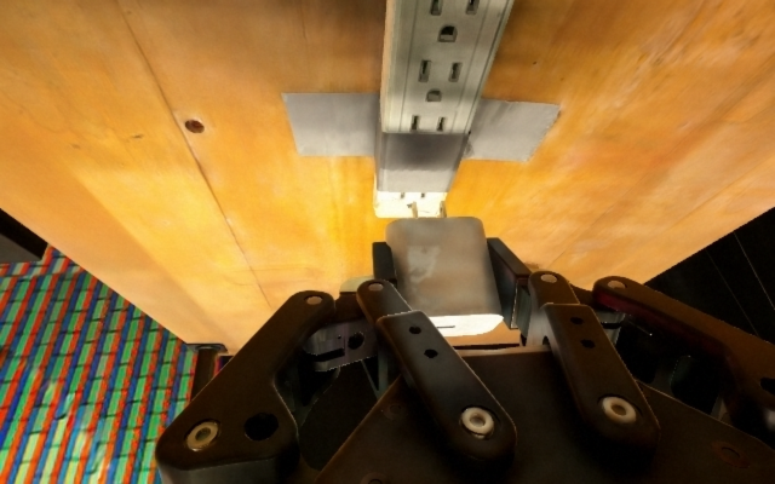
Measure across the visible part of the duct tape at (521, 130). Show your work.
True size ≈ 14.8 cm
Edges: (294, 138), (534, 150)
Size in pixels = √((534 − 294)² + (150 − 138)²) = 240 px
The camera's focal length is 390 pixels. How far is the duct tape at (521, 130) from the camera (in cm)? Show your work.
Depth = focal length × true size ÷ size in pixels = 390 × 14.8 ÷ 240 = 24.1 cm
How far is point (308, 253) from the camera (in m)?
0.348
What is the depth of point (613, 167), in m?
0.267
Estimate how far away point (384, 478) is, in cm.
6.3
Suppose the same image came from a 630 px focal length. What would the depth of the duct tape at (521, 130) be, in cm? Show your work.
Depth = focal length × true size ÷ size in pixels = 630 × 14.8 ÷ 240 = 38.9 cm
